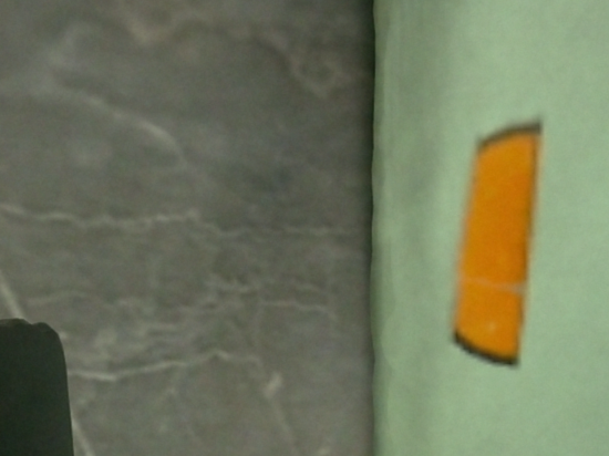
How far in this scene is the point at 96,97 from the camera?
0.175m

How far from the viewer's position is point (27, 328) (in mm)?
90

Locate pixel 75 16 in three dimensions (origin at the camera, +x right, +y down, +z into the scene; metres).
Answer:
(-0.031, -0.028, 0.172)

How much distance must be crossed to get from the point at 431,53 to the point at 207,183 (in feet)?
0.118

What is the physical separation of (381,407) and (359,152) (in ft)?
0.121

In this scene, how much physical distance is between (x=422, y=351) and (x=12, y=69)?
6.8cm

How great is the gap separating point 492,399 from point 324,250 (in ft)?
0.105

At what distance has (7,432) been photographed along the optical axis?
0.281 ft

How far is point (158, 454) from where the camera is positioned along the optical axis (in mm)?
187

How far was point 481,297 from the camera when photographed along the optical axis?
17.8 centimetres

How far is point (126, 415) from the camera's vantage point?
18.5 cm

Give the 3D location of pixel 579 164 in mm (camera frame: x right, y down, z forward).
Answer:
(38, -9, 174)

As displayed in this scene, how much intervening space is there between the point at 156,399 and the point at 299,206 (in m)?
0.035

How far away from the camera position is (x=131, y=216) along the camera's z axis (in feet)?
0.587

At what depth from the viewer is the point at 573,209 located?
0.576 feet

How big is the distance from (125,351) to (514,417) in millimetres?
57

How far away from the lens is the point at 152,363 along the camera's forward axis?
0.603ft

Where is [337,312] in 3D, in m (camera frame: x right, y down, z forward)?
(0.005, 0.012, 0.184)
